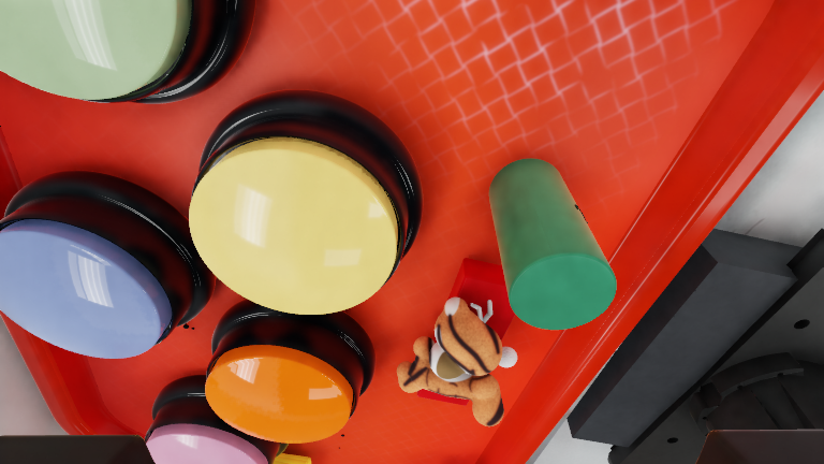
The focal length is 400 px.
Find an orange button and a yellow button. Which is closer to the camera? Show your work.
Orange button: at (279, 396), depth ≈ 18.5 cm
Yellow button: at (275, 192), depth ≈ 12.3 cm
Comparison: 12.3 < 18.5
Closer: yellow button
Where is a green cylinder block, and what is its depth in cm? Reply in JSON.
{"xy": [555, 272], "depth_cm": 10.7}
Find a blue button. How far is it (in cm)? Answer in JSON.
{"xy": [129, 264], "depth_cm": 15.4}
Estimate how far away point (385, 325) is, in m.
0.21
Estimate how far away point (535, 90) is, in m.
0.14
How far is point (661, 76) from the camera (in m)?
0.13
